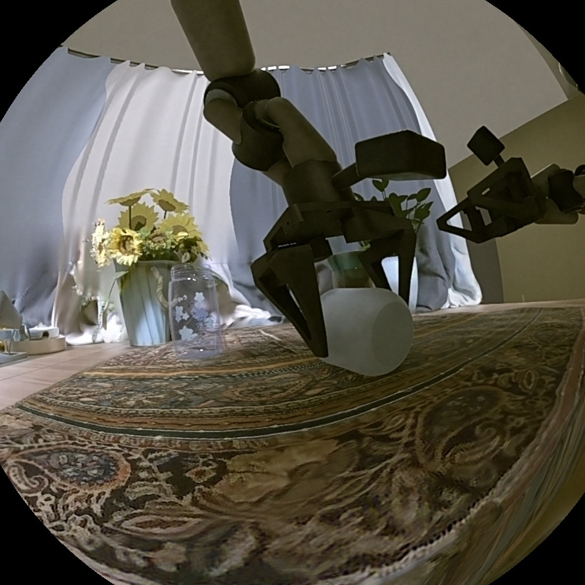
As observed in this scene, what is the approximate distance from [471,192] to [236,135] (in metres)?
0.22

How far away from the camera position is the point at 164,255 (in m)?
0.44

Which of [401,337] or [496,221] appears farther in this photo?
[496,221]

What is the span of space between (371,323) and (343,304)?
2.9 cm

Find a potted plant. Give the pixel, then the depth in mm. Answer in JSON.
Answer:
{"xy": [393, 200], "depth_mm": 518}

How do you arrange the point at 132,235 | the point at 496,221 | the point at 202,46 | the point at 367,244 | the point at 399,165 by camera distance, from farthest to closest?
the point at 367,244 > the point at 132,235 > the point at 496,221 > the point at 202,46 > the point at 399,165

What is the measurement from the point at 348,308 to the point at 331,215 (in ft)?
0.23

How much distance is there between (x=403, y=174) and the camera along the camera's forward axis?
0.11 metres

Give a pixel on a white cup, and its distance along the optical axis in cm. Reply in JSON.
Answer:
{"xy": [383, 320], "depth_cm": 15.1}

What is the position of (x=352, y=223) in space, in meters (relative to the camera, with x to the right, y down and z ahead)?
(0.043, -0.050, 0.164)

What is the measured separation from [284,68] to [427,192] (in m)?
0.84

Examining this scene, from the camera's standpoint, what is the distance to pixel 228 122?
166 mm

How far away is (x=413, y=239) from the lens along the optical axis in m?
0.19

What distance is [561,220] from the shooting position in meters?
0.15

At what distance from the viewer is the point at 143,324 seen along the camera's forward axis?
43.4 cm

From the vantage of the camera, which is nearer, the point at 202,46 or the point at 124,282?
the point at 202,46

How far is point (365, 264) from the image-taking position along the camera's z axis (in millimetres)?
233

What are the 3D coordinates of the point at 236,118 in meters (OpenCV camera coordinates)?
(-0.049, -0.149, 0.164)

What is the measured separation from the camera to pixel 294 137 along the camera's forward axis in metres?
0.16
